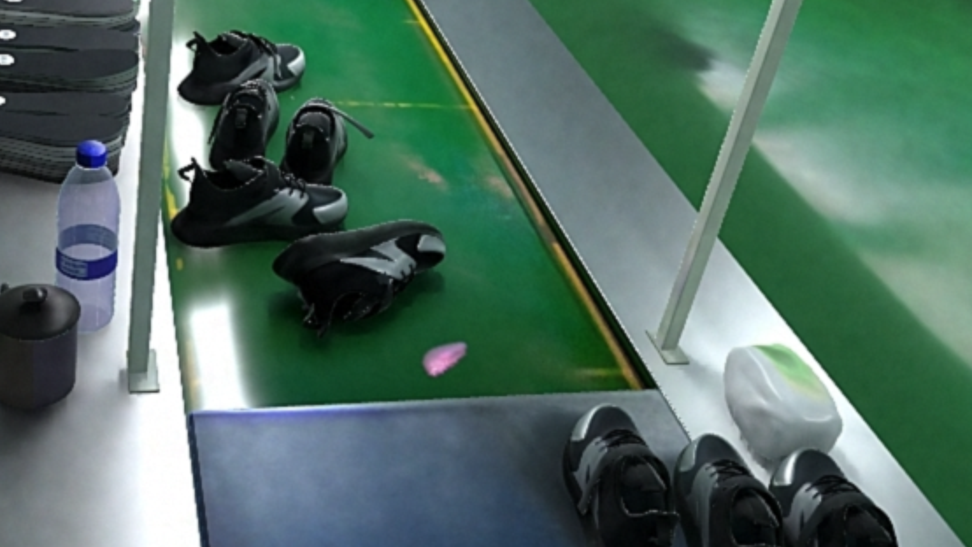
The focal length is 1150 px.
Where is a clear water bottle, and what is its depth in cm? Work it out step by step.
Pixel: (93, 234)
Endpoints: (56, 245), (117, 248)
Size in the image = √((117 - 56)² + (248 - 245)²) = 61 px
Actual size ≈ 6.4 cm
Depth = focal length × actual size / size in the image = 1150 × 6.4 / 61 = 120.7 cm
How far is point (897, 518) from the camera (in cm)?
125.4
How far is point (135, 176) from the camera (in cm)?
159.6
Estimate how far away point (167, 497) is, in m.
1.119
